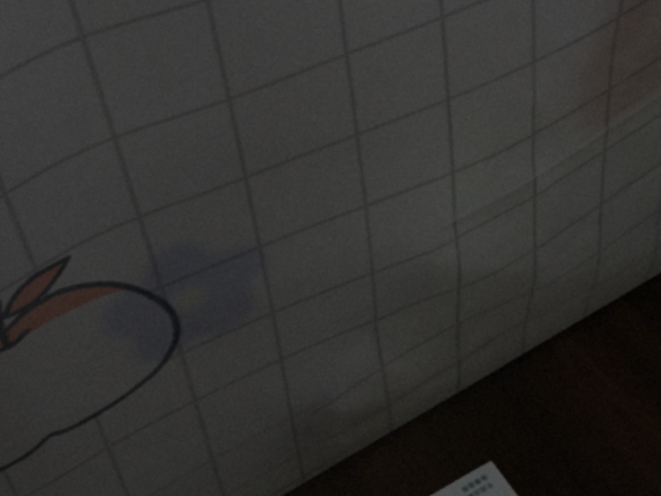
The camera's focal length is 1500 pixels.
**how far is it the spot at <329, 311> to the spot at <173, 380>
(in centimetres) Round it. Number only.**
12

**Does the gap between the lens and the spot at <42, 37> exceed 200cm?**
no

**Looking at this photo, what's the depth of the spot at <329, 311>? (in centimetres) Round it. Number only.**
110

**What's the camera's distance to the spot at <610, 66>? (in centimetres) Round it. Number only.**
103

